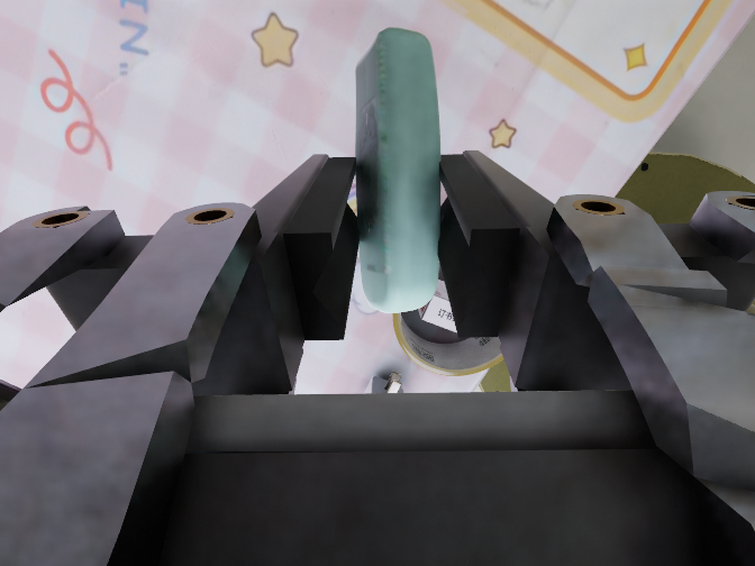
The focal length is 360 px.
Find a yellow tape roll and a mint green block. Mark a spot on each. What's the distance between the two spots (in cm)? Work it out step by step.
Yellow tape roll: pixel (462, 364), depth ≈ 22.4 cm
Mint green block: pixel (399, 161), depth ≈ 8.6 cm
Offset across the image ≈ 7.9 cm
Depth offset = 22.4 − 8.6 = 13.8 cm
Total distance = √(offset across the image² + depth offset²) = √(7.9² + 13.8²) = 15.9 cm
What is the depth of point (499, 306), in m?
0.06
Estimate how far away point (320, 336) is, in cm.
6.8
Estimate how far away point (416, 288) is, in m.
0.10
